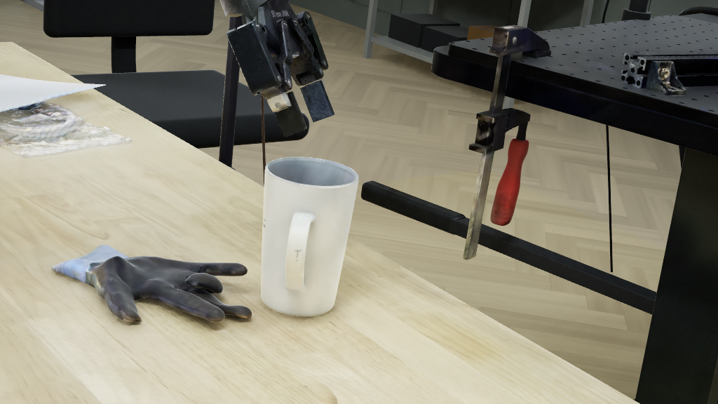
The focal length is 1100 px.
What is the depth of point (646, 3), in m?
1.560
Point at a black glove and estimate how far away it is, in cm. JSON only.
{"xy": [134, 274], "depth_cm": 99.0}
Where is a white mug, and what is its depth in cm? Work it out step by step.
Location: (304, 280)
Opposite edges: (305, 316), (312, 157)
Span in the image = sqrt((312 - 305)**2 + (316 - 157)**2) = 159 px
Physical span ~ 14.6 cm
Distance = focal length * physical span / span in the image = 1100 * 14.6 / 159 = 101.0 cm
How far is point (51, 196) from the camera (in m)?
1.204
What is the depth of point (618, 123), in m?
1.087
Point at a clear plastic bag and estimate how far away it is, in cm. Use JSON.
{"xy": [61, 129], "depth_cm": 140.0}
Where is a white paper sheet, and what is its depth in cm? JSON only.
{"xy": [20, 94], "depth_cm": 150.2}
